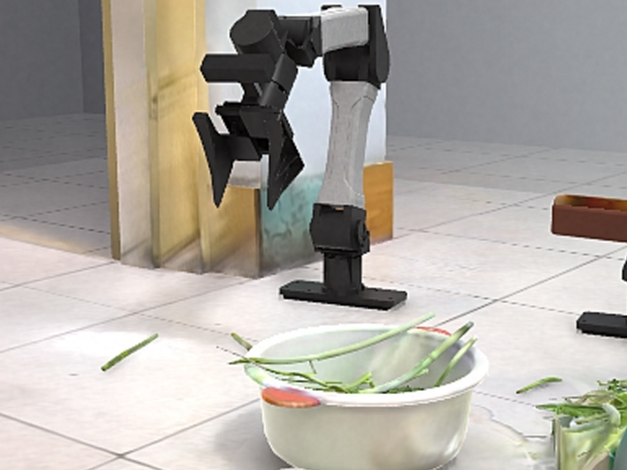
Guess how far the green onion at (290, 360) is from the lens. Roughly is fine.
approx. 1.2 m
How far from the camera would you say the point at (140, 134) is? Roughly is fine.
approx. 2.0 m
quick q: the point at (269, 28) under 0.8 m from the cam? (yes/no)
no
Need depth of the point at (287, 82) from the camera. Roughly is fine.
approx. 1.5 m
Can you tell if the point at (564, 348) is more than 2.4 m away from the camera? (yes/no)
no
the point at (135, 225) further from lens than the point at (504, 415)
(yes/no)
yes
